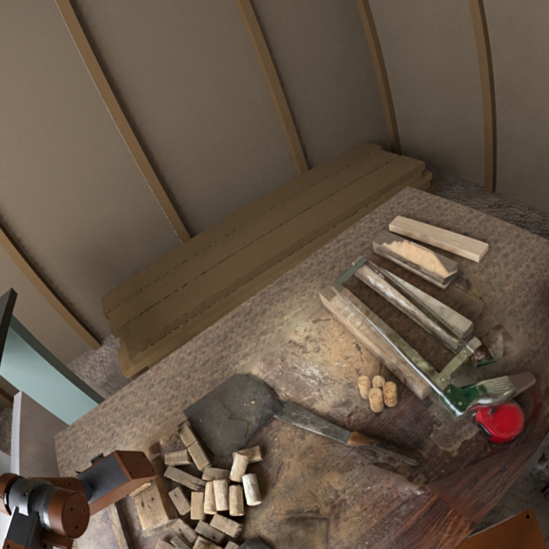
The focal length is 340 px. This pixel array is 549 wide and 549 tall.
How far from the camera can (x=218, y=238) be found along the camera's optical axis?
1.88 metres

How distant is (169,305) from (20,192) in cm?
105.9

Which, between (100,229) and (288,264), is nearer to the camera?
(288,264)

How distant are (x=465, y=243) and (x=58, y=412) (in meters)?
1.68

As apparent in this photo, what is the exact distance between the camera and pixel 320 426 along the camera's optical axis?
501mm

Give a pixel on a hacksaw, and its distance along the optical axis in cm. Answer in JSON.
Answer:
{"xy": [493, 391], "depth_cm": 40.0}

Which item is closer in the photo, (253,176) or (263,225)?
(263,225)

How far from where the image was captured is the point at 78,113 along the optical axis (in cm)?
142.1

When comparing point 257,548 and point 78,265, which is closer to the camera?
point 257,548

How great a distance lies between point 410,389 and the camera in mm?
497

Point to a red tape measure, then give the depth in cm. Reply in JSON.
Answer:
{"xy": [495, 429], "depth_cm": 36.9}

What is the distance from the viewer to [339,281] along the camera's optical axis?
67.0cm

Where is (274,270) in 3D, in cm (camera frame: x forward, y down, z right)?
(161.9, -1.9, -0.2)

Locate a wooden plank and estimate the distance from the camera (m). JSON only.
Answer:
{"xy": [377, 280], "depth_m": 0.646}

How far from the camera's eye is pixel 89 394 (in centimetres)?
131.8

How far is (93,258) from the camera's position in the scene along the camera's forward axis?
1.82 m

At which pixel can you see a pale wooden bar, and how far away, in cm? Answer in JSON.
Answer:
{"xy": [403, 226], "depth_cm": 77.5}

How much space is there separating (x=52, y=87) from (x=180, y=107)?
28.68 inches

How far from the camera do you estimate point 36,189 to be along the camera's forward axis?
1.48m

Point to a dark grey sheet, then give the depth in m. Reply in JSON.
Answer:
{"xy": [234, 402], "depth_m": 0.590}

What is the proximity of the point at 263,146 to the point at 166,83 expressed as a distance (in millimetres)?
723

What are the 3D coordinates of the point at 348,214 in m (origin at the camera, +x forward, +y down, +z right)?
(1.698, -0.306, 0.382)

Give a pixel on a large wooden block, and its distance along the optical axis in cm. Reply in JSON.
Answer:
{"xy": [148, 505], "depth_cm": 45.4}
